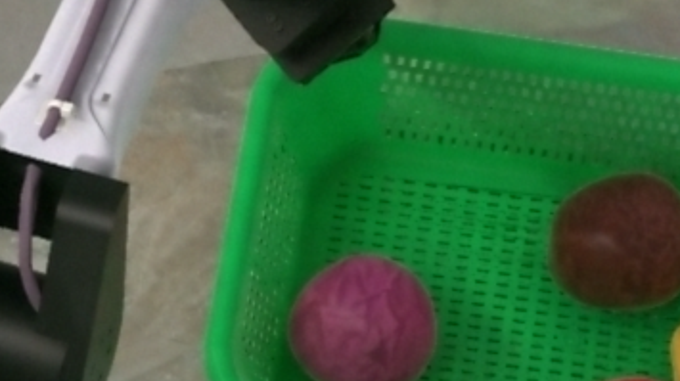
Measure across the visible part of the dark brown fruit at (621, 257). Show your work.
Real size ≈ 7.4 cm
Edges: (621, 174), (621, 311)
Size in pixels = 311 − 174 = 137 px
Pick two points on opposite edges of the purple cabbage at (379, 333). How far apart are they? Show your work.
Real size ≈ 7.8 cm
Edges: (299, 294), (430, 359)
Size in pixels = √((430 − 299)² + (359 − 294)²) = 146 px
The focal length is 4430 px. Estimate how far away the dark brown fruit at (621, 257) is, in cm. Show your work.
Depth = focal length × real size / size in pixels = 4430 × 7.4 / 137 = 239.3 cm
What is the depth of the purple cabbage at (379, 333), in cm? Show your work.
Depth = focal length × real size / size in pixels = 4430 × 7.8 / 146 = 236.7 cm
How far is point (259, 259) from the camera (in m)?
2.35
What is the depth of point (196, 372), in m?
2.40
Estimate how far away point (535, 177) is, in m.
2.46
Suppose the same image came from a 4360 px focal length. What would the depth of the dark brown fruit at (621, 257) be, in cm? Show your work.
Depth = focal length × real size / size in pixels = 4360 × 7.4 / 137 = 235.5 cm
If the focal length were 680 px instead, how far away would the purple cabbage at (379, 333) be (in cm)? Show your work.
Depth = focal length × real size / size in pixels = 680 × 7.8 / 146 = 36.3 cm
